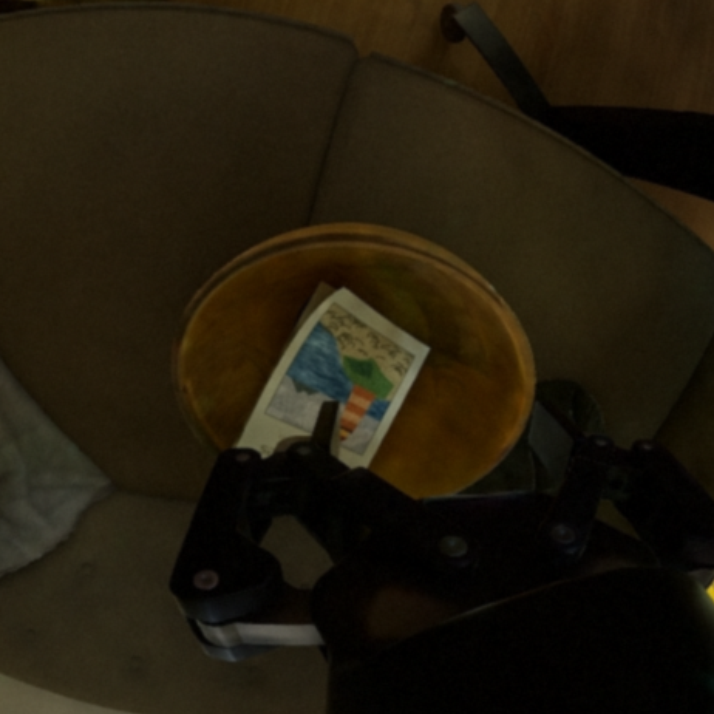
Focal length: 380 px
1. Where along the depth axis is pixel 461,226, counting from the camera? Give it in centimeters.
33.2 centimeters.
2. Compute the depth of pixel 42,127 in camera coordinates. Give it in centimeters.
20.7 centimeters.
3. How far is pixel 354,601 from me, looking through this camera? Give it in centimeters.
6.3 centimeters.
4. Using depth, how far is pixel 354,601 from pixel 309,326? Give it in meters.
0.251 meters.
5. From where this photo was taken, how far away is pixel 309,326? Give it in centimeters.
30.0 centimeters.
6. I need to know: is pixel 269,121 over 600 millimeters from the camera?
No.
